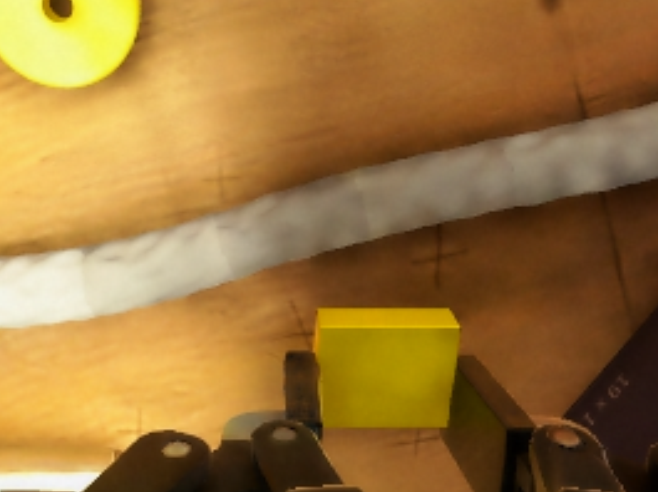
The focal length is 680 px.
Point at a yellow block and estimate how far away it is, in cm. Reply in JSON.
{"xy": [351, 351], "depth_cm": 15.4}
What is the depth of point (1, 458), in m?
0.196
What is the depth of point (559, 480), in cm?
10.8
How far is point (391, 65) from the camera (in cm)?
16.9
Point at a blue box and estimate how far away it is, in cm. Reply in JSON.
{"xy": [629, 396], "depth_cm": 18.4}
